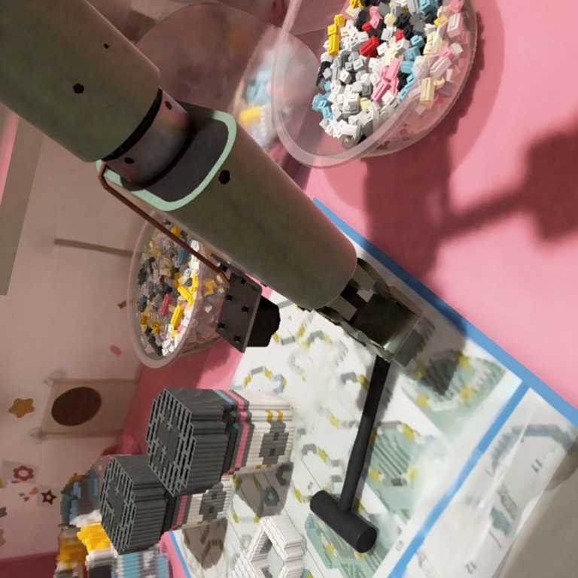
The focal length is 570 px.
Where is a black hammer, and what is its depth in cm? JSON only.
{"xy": [350, 527], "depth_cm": 37.7}
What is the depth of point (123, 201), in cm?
26.3
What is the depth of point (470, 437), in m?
0.33
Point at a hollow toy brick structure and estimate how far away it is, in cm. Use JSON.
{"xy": [197, 436], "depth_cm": 38.9}
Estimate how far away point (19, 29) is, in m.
0.17
